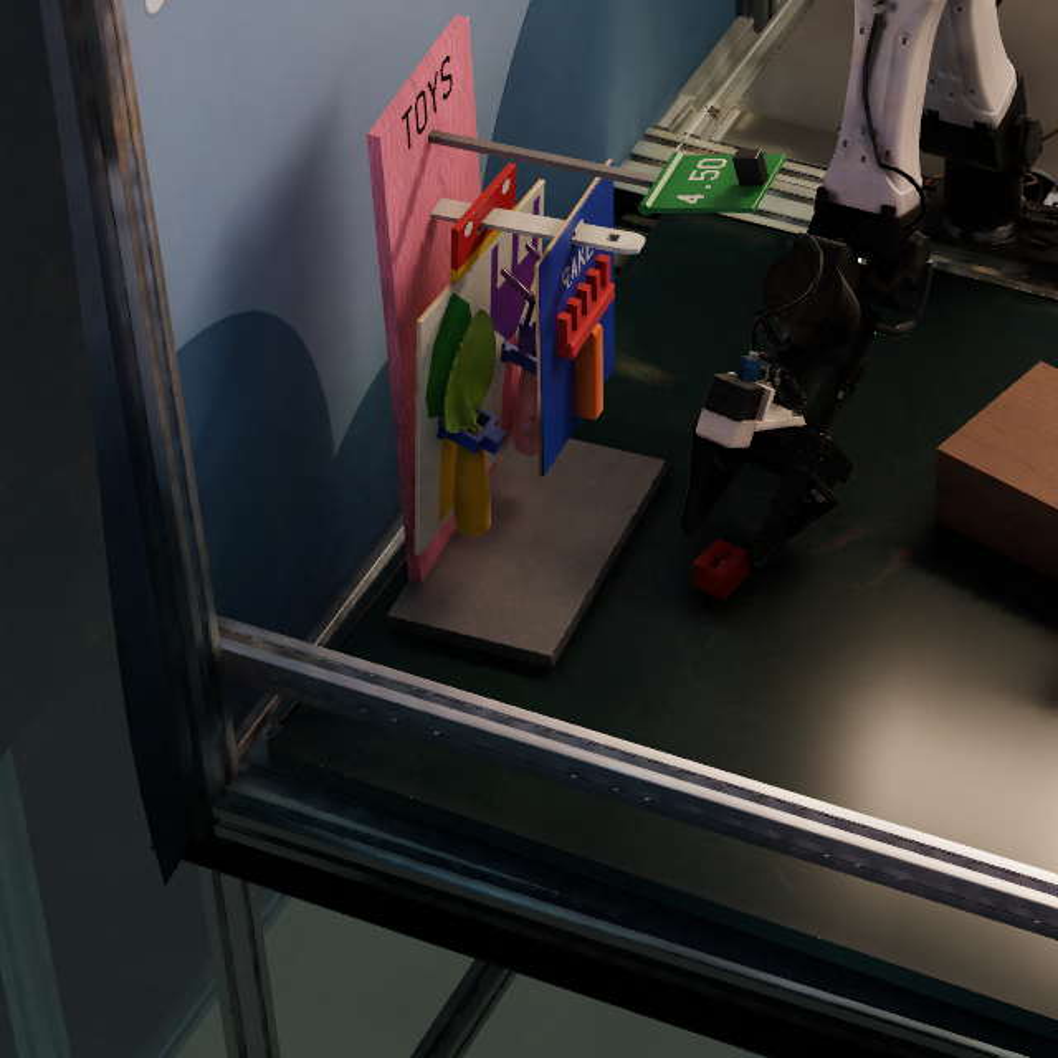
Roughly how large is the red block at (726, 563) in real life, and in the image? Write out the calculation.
Real size: about 4.3 cm
Endpoints: (700, 590), (742, 548)
Size in pixels = sqrt((742 - 700)^2 + (590 - 548)^2) = 59 px
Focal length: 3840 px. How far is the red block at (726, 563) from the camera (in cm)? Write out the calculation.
Depth = focal length * real size / size in pixels = 3840 * 4.3 / 59 = 279.9 cm
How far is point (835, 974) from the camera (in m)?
2.568
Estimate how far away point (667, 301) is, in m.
3.090
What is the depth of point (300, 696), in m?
2.667
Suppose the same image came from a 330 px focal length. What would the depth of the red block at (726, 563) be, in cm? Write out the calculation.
Depth = focal length * real size / size in pixels = 330 * 4.3 / 59 = 24.1 cm
